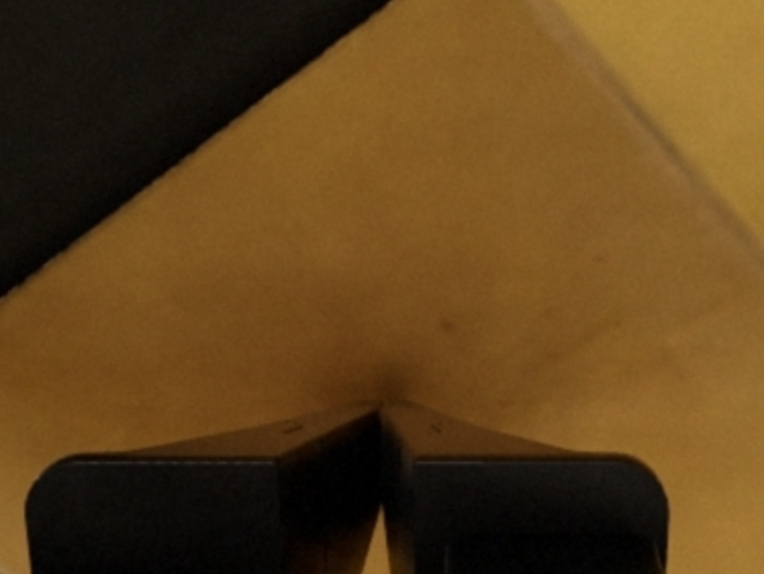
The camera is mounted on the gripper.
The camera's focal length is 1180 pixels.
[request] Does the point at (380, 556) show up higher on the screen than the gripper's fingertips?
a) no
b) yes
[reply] a
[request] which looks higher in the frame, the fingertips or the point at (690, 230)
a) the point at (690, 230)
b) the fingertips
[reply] a
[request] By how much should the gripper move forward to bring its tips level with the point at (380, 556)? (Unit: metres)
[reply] 0.018 metres
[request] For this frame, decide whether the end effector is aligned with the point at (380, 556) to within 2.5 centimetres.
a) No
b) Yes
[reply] a
